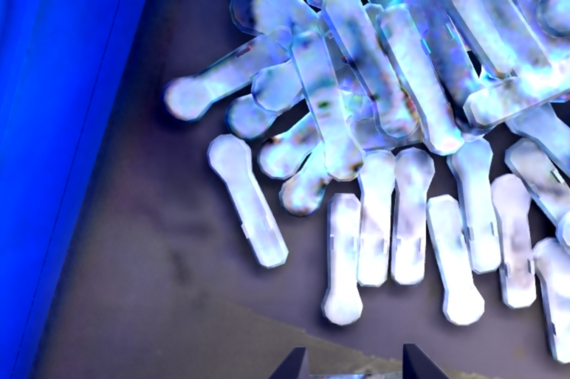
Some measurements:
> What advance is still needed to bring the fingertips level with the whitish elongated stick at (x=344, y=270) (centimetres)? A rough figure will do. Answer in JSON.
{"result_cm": 3}
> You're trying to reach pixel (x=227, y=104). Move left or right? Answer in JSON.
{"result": "left"}
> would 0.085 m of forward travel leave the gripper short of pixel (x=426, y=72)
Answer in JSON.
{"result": false}
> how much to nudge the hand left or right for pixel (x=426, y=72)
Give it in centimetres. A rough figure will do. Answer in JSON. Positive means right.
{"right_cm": 2}
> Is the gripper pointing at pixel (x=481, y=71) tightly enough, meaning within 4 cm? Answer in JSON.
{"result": false}
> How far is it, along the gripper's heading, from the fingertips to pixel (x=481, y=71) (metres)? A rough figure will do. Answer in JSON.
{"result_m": 0.04}
